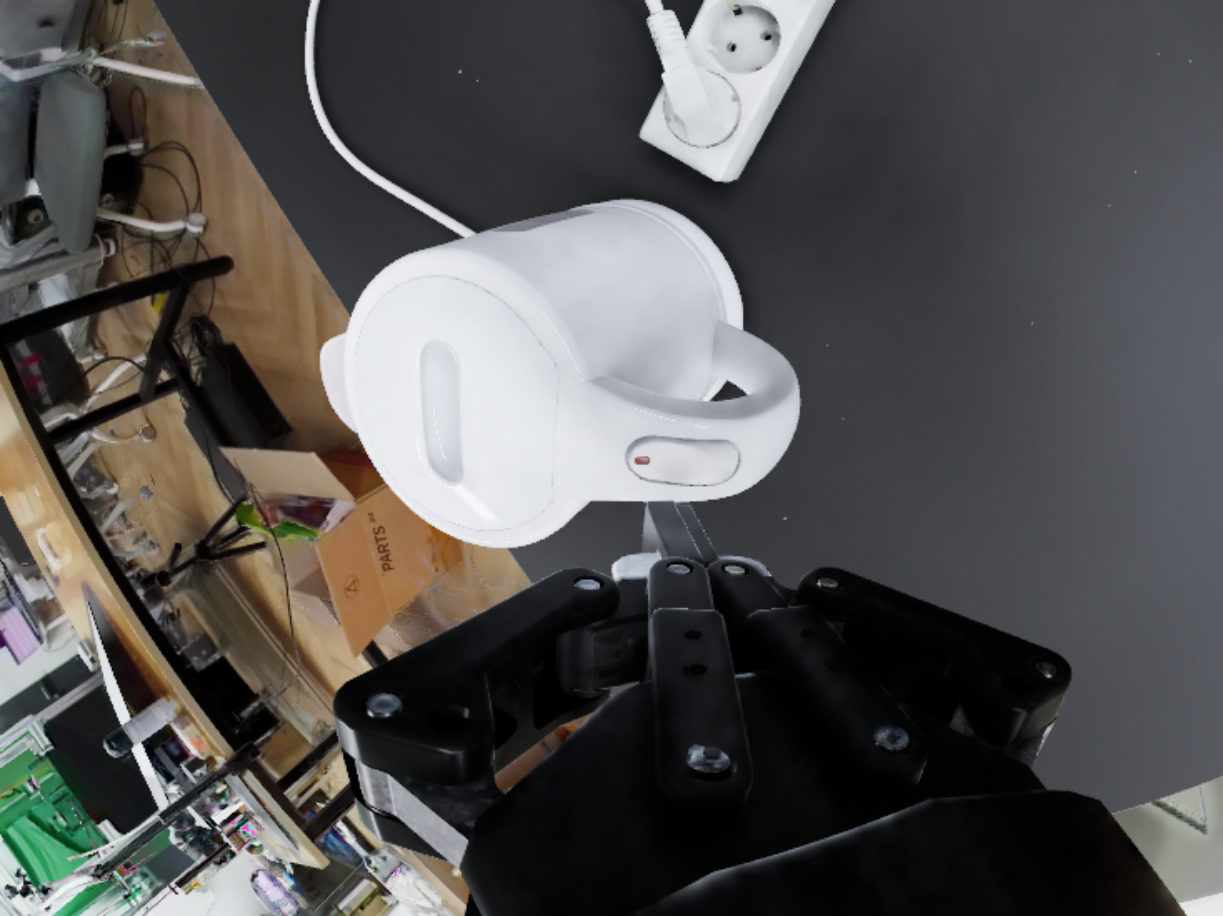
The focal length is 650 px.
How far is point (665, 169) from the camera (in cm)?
33.4
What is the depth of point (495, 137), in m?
0.379
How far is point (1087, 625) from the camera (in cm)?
28.9
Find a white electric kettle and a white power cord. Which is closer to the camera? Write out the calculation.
White electric kettle: at (479, 427), depth ≈ 23.6 cm
White power cord: at (350, 159), depth ≈ 43.8 cm
Compare the depths: 23.6 < 43.8
Closer: white electric kettle
